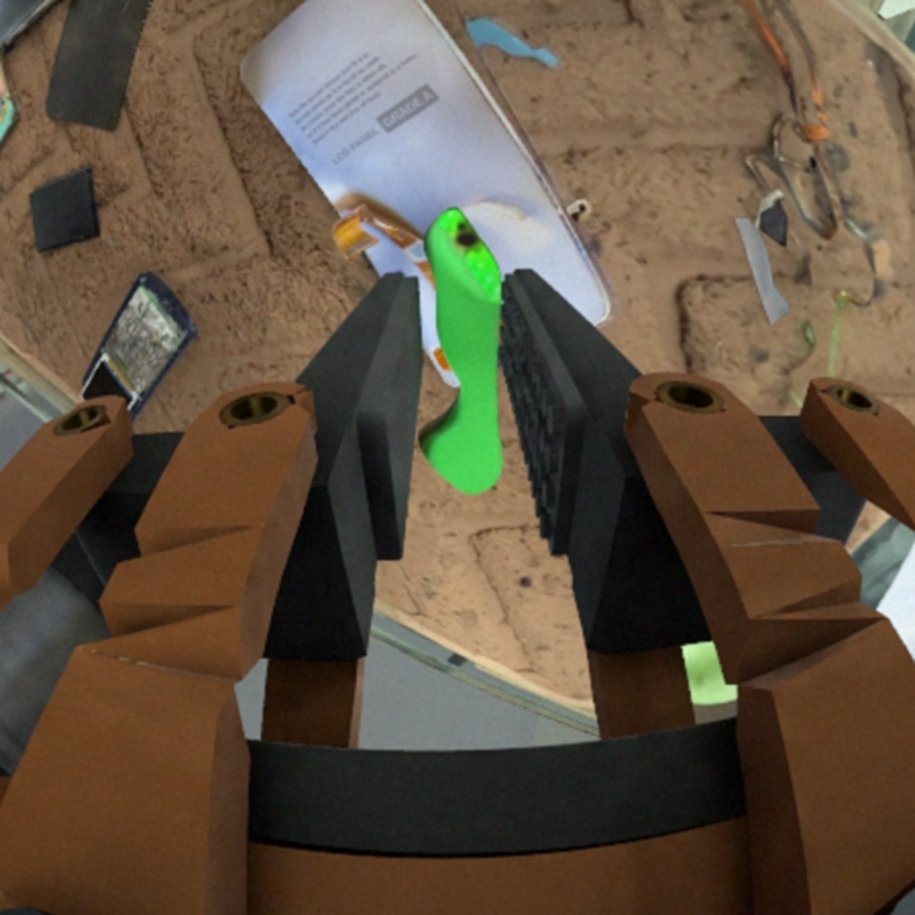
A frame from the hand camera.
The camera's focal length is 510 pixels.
### whats the distance to the black screen sheet near (98,74) from the gripper fingers
1) 25.9 cm
2) 12.3 cm
3) 5.9 cm
4) 2.8 cm
1

### Along the tool's pointing axis, how far past the tip is the blue film scrap near (488,33)?
1) 9.6 cm
2) 5.1 cm
1

### Relative to my gripper, is the blue film scrap near (488,33) on the left or the right?
1) right
2) left
1

